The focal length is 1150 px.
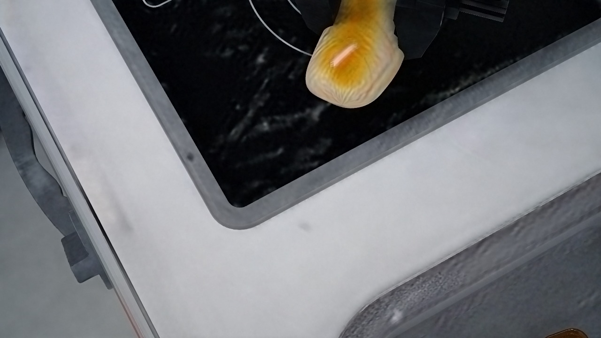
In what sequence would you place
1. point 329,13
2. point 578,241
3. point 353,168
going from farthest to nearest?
point 578,241 → point 353,168 → point 329,13

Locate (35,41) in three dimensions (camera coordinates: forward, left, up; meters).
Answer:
(0.492, 0.114, 0.055)

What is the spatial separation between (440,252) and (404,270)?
0.02 metres

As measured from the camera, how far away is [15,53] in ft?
1.61

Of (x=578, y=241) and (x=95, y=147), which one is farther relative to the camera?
(x=578, y=241)

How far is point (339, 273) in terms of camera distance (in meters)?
0.46

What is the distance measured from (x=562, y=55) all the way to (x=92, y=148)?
0.20 meters

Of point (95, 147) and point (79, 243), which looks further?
point (79, 243)

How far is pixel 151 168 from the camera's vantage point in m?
0.47

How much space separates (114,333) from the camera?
1.14 meters

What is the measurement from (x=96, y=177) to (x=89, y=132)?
0.02m

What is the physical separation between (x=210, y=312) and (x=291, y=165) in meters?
0.07

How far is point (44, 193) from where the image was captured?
0.62 meters

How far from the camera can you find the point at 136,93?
0.48 metres

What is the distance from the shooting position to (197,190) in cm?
46.8

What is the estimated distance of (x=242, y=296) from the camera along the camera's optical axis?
452 millimetres

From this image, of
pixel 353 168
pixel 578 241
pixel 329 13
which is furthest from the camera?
pixel 578 241

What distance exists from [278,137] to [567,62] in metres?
0.13

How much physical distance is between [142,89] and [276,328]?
116 millimetres

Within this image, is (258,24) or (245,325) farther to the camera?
(258,24)

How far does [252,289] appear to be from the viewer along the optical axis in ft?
1.49

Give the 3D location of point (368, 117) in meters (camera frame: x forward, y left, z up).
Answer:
(0.474, -0.028, 0.021)

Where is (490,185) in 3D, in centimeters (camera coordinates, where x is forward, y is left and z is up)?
(46.7, -7.7, -0.7)
